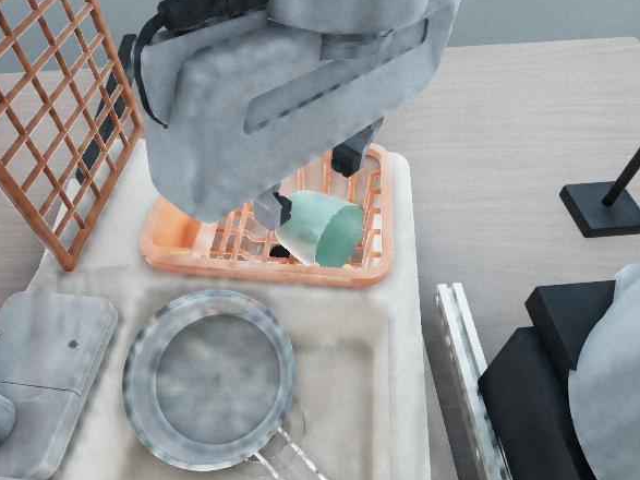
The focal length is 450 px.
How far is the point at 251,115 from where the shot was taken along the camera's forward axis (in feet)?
0.61

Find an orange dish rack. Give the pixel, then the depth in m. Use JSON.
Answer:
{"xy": [169, 249], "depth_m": 0.277}

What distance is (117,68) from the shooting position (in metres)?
0.32

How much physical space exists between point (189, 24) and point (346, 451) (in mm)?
237

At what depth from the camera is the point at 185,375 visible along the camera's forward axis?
27.9 cm

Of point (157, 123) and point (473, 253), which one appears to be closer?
point (157, 123)

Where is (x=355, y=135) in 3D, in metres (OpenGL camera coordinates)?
(0.024, 0.070, -0.299)

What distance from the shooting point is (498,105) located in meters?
0.56

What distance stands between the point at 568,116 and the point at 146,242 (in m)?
0.52

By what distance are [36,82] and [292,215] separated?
16.2 cm

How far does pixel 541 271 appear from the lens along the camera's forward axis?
409 mm

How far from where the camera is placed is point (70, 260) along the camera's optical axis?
274 millimetres

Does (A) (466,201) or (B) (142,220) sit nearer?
(B) (142,220)

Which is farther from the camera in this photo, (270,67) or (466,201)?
(466,201)

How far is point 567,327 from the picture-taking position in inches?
9.50

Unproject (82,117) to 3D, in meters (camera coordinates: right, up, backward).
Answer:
(-0.296, 0.153, -0.548)

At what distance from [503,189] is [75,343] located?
41.5 cm

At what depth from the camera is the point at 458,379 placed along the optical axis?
338mm

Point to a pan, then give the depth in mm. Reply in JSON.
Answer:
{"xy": [183, 409], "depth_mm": 272}
